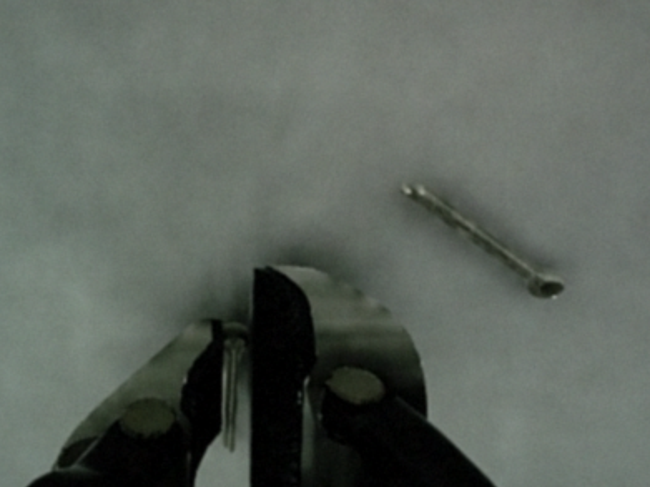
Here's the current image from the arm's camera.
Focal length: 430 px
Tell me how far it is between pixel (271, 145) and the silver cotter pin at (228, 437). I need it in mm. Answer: 97
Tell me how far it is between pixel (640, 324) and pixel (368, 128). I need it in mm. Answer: 104
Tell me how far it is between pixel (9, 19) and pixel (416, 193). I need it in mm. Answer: 90
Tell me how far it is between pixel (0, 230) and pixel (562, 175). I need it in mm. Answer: 129
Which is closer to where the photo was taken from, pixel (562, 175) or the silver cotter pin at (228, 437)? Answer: pixel (562, 175)
